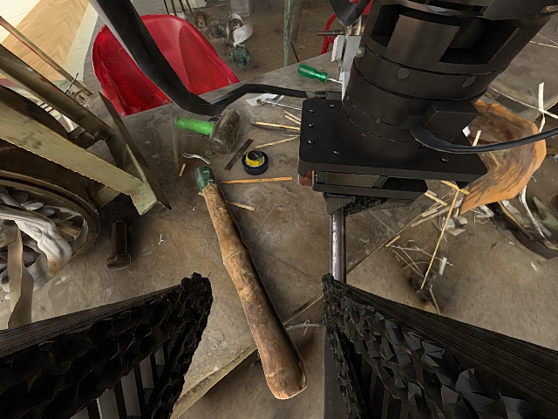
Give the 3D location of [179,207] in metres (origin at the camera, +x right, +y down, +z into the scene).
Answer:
(-0.188, -0.004, 0.329)

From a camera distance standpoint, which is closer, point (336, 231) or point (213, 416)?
point (336, 231)

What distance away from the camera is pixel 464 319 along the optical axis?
467 mm

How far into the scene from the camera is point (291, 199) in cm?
33.8

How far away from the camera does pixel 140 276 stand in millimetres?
266

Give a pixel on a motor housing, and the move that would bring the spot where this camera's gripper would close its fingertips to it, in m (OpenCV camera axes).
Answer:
[43,162], offset (-0.268, -0.091, 0.125)

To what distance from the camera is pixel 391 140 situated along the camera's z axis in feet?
0.28

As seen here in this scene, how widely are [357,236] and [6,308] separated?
52.5 centimetres

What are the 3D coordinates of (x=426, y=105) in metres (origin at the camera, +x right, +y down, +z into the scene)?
(0.058, -0.041, 0.069)

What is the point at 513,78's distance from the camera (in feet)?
1.89

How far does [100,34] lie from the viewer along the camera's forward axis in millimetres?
762

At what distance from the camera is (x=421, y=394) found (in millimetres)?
27

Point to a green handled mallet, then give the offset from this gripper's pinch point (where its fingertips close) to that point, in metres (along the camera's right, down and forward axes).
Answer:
(227,123), offset (-0.106, -0.221, 0.297)

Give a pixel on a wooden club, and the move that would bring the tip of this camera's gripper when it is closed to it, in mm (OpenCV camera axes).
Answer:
(263, 329), offset (-12, 104, 126)

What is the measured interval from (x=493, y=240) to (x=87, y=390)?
3.082ft

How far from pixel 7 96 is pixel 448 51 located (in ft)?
1.53

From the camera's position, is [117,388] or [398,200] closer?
[117,388]

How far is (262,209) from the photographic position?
327mm

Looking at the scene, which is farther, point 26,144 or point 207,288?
point 26,144

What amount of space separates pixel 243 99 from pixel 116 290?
52.3cm
